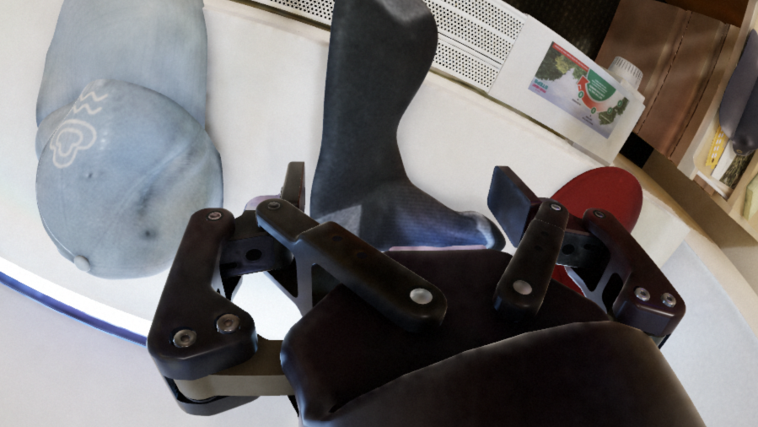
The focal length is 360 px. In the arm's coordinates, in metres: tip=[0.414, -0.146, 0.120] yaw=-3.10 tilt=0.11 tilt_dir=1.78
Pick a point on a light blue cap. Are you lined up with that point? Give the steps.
Light blue cap: pixel (107, 147)
Spot straight below the gripper: (378, 113)
Gap right in the image: about -0.177 m
Gap up in the image: about -0.007 m
Image right, in the arm's axes = (cos(yaw), sin(yaw)) = (cos(-3.10), sin(-3.10)) = (-0.999, -0.042)
Image up, in the arm's axes = (-sin(yaw), cos(yaw)) = (0.042, -0.999)
Move = gap right * image right + gap up * image up = -0.177 * (-0.999, -0.042) + (-0.007) * (0.042, -0.999) = (0.177, 0.014) m
Goal = tip + move = (0.414, -0.146) + (0.177, 0.014) = (0.591, -0.132) m
Length of the move = sqrt(0.177^2 + 0.014^2) = 0.178 m
Lined up (within 0.02 m)? 0.178 >= 0.02, so no
